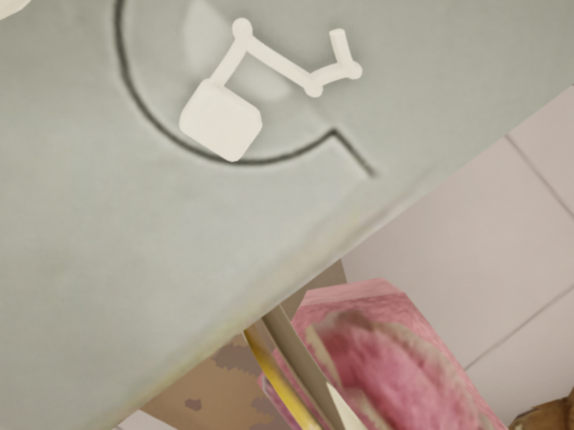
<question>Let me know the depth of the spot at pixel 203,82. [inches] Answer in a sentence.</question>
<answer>The depth of the spot at pixel 203,82 is 6.5 inches.</answer>
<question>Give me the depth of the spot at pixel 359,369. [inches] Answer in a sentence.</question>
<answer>In this image, the depth of the spot at pixel 359,369 is roughly 21.9 inches.</answer>
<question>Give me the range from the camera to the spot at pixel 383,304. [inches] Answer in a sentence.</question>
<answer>By my estimate, the spot at pixel 383,304 is 24.6 inches from the camera.</answer>
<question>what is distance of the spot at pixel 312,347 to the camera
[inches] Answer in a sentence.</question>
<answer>The depth of the spot at pixel 312,347 is 23.1 inches.</answer>
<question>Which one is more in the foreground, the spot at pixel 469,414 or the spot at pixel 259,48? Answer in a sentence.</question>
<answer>Of the spot at pixel 469,414 and the spot at pixel 259,48, the one in front from the camera's view is the spot at pixel 259,48.</answer>
